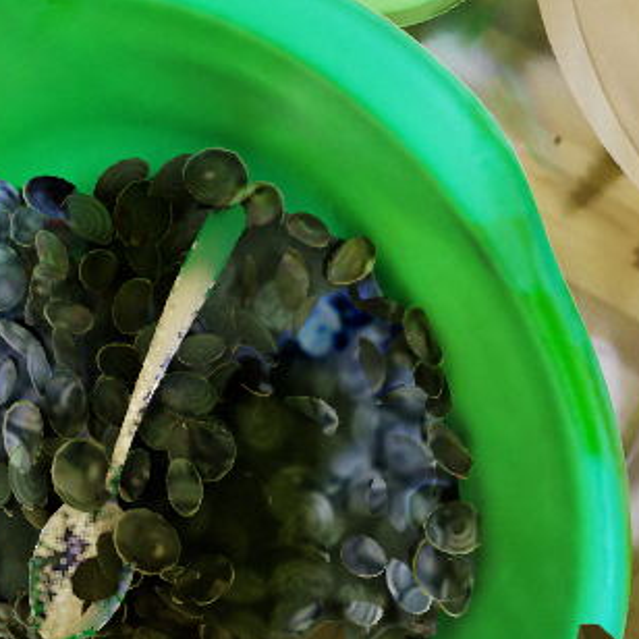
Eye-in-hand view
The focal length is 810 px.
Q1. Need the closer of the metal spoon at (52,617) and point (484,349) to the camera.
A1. point (484,349)

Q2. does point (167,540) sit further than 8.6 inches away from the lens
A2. yes

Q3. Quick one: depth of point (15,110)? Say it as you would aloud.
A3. twelve inches

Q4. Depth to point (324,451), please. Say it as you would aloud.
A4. twelve inches

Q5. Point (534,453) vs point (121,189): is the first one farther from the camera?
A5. no

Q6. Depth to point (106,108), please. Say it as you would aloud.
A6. twelve inches

